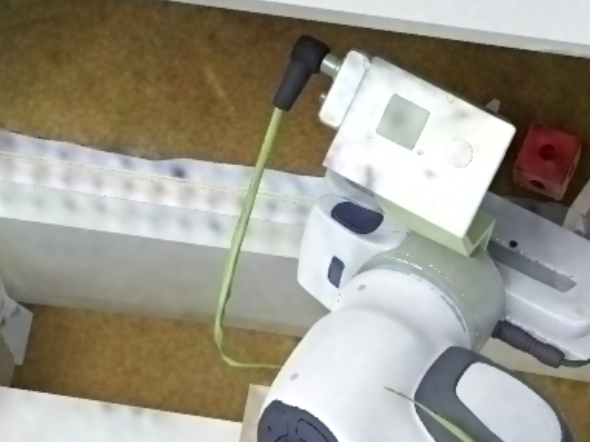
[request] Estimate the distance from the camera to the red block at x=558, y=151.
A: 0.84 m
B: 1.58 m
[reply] B
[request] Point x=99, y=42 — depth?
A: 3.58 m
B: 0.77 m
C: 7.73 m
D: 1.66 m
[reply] D
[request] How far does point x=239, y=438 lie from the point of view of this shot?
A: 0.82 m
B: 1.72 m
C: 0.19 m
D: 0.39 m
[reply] B
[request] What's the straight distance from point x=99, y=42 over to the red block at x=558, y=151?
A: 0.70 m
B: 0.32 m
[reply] B
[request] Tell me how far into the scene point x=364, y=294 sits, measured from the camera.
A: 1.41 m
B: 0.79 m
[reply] A
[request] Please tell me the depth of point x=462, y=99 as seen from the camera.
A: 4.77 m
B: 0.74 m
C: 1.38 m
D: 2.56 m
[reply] C
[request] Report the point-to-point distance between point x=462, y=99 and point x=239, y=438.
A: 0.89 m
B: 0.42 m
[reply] B
